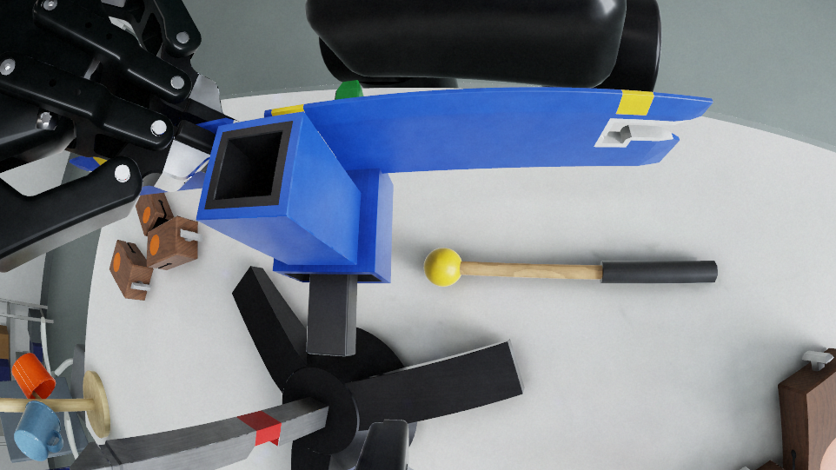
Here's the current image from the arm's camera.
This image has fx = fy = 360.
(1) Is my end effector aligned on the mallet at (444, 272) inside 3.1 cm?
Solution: no
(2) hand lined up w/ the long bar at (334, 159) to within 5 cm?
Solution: no
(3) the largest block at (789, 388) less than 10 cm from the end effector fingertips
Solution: no
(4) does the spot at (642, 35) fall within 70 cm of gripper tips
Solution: yes
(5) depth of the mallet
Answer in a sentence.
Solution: It's about 20.6 cm away.
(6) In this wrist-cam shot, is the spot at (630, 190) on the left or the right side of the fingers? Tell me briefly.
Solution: My answer: right.
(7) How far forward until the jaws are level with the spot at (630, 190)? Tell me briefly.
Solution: 10.3 cm forward.
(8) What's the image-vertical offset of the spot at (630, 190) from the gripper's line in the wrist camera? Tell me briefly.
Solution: 9.7 cm up in the wrist view.
